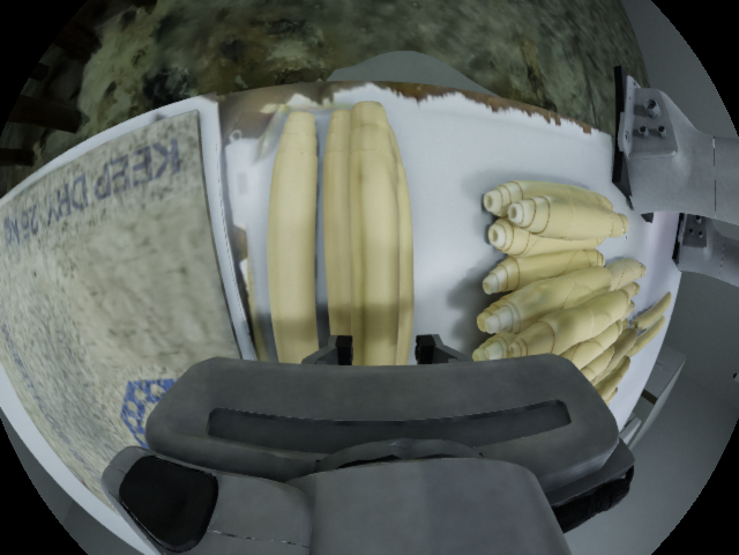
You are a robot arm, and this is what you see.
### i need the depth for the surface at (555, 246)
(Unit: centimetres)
approx. 20.6 cm

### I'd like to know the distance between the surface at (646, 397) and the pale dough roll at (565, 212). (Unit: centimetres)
approx. 189.6 cm

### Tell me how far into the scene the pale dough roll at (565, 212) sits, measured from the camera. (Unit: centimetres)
approx. 16.8 cm

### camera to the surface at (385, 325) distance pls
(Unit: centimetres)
approx. 17.2 cm

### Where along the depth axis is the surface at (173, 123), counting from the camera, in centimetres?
approx. 13.3 cm

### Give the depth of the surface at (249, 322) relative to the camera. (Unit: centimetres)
approx. 19.2 cm

